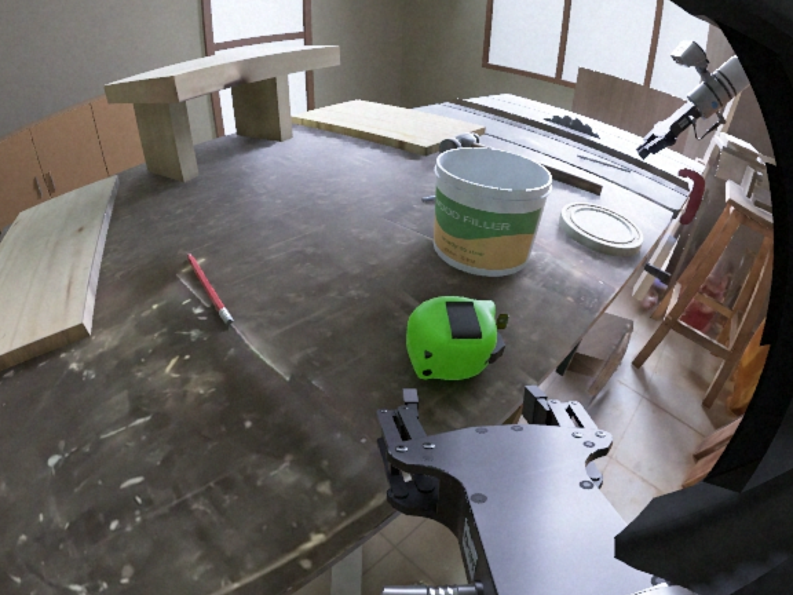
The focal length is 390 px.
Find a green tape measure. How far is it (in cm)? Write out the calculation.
Pixel: (463, 329)
Edges: (406, 338), (502, 338)
Span in pixels = 502 - 406 = 96 px
Physical span ≈ 6.7 cm
Distance from the camera = focal length · physical span / span in pixels = 390 · 6.7 / 96 = 27.2 cm
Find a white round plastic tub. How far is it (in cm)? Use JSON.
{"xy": [471, 208], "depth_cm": 31.8}
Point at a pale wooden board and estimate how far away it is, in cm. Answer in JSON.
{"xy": [44, 314], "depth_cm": 27.0}
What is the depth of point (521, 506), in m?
0.096
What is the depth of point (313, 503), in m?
0.191
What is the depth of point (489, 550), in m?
0.079
